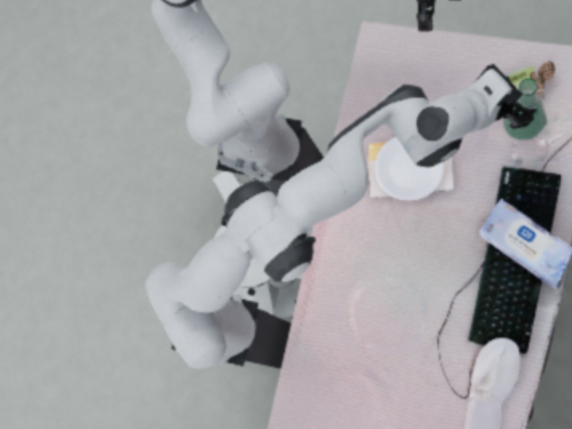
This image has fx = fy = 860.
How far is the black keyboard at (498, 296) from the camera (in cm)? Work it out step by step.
Physical span ~ 14.1 cm
Edge pixels: (477, 292), (536, 304)
Span in the image = sqrt((536 - 477)**2 + (304 - 292)**2) = 60 px
Depth = focal length * physical span / span in the image = 860 * 14.1 / 60 = 202.1 cm
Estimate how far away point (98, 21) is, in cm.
334.1
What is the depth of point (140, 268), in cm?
313.3
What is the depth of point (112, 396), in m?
3.079
